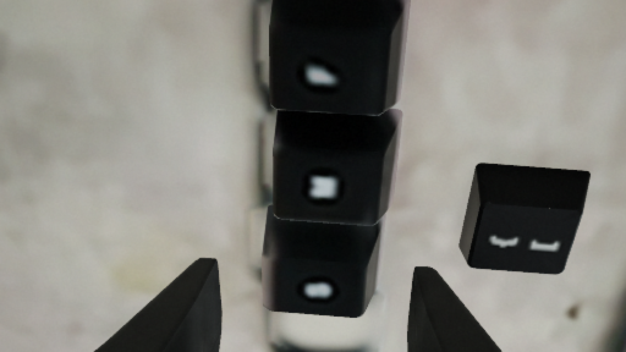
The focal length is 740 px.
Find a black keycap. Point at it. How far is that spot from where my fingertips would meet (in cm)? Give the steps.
Where the fingertips would meet: at (315, 291), depth ≈ 11.7 cm
Black keycap: at (515, 225), depth ≈ 10.9 cm
Forward = object depth - fingertip depth = 10.9 - 11.7 = -0.8 cm
Right of the fingertips ≈ 2.9 cm
Down from the fingertips ≈ -1.1 cm
Total distance = √(forward² + right² + down²) = √((-0.8)² + 2.9² + (-1.1)²) = 3.2 cm
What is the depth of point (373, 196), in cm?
10.6
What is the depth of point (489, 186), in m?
0.109
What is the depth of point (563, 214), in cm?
10.7
